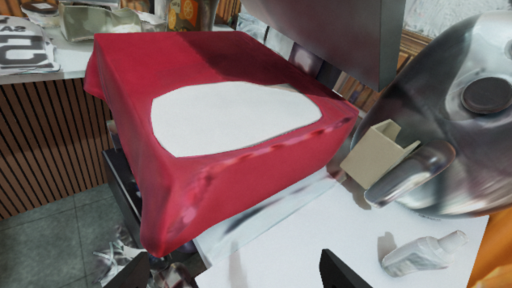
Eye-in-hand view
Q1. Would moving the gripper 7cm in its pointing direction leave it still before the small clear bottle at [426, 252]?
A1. Yes

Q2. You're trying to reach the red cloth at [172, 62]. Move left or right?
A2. For the red cloth at [172, 62], it's left.

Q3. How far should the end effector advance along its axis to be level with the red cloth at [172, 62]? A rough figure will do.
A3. The red cloth at [172, 62]: 36cm.

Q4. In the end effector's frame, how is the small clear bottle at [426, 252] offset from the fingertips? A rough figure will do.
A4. It's 24cm to the right, 13cm down and 12cm forward in the gripper's frame.

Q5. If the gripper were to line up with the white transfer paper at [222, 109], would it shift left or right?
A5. Left, I think.

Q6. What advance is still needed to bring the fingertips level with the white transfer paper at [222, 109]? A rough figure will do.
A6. 25cm ahead.

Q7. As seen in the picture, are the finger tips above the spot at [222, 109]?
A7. No.

